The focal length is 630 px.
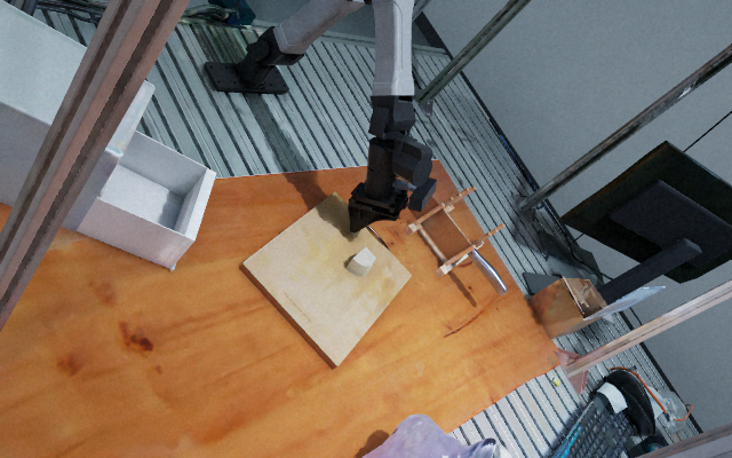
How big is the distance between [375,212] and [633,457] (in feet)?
2.92

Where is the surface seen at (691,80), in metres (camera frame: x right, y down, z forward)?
(0.777, -0.354, 1.513)

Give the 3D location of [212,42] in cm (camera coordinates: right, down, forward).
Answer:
(-33.8, -40.8, 139.2)

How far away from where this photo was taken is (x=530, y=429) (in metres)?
1.33

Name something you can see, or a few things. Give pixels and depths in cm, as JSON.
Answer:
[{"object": "open cardboard box", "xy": [558, 320], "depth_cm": 154.0}, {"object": "wooden dish rack", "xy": [476, 243], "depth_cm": 141.5}, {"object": "wooden cutting board", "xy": [309, 289], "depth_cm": 113.6}, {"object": "knife", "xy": [446, 239], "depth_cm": 142.5}]

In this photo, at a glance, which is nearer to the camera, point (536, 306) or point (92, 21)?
point (92, 21)

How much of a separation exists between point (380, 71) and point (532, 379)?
776mm

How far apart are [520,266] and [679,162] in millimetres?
459

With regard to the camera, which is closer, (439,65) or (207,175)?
(207,175)

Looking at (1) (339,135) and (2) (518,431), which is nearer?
(2) (518,431)

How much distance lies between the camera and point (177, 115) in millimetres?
1205

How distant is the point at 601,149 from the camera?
5.504ft

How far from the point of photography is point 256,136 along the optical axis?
131.1 cm

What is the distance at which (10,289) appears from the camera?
569mm

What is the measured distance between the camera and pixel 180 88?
1.25m

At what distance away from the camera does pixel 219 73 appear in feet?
4.33

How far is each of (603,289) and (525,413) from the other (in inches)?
22.69

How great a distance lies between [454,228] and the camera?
1.40m
